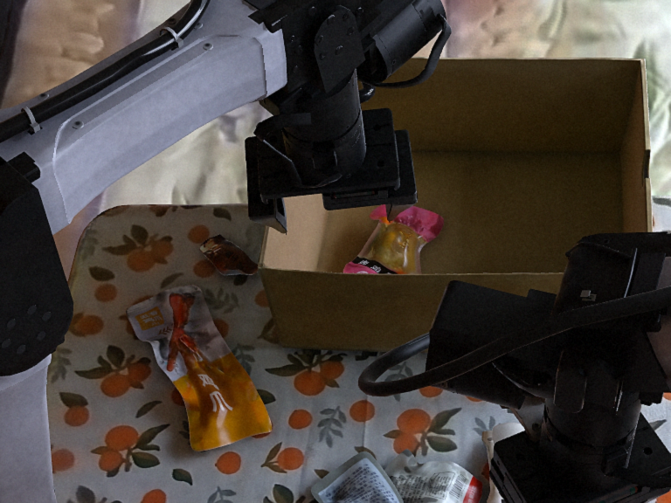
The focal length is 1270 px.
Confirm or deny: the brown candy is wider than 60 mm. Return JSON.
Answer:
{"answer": false}
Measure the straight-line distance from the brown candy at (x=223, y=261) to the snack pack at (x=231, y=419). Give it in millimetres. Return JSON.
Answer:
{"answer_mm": 173}
